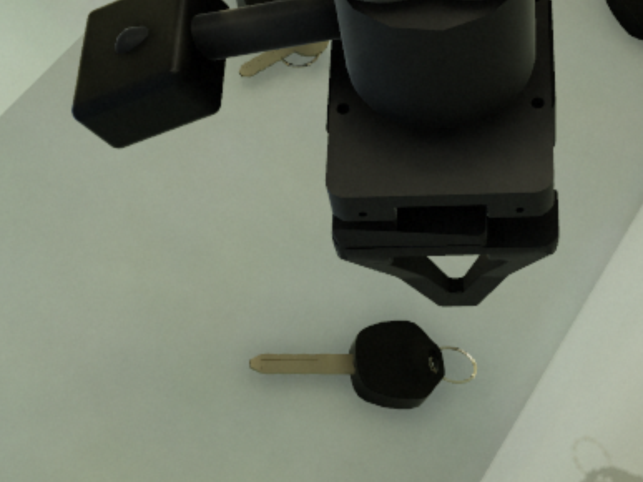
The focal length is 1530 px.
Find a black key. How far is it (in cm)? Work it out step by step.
Position in the image: (391, 379)
Edge pixels: (363, 329), (363, 400)
Size in pixels = 400 − 329 = 71 px
True size ≈ 2.7 cm
Depth = focal length × true size / size in pixels = 1530 × 2.7 / 71 = 58.2 cm
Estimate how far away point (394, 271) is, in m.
0.486
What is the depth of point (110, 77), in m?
0.449
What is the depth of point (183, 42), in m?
0.443
